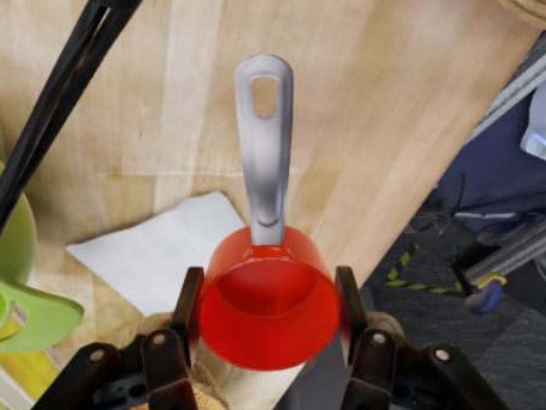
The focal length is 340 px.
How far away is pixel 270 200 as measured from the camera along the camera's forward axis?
12.3 centimetres

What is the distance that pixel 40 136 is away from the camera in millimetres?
97

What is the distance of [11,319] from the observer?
351mm

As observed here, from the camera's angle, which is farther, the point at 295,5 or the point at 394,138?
the point at 394,138

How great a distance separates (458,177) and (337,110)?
1.101 feet

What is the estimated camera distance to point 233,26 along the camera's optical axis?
18.4cm

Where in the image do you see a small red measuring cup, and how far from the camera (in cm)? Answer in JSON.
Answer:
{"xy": [253, 301], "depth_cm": 17.9}

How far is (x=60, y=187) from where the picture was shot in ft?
0.842

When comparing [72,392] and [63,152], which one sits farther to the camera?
[63,152]

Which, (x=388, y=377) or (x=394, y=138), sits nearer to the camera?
(x=388, y=377)

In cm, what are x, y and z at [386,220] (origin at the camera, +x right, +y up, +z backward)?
(9.4, -1.2, -28.3)

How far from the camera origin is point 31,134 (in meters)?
0.093

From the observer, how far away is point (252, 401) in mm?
525

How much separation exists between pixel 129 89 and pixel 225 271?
0.142 m

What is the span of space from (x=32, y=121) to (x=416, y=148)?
0.223m

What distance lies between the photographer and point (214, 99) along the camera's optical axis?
212mm

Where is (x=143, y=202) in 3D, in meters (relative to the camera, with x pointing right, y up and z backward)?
(-0.103, 0.003, -0.268)

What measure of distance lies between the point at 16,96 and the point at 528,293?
0.854m
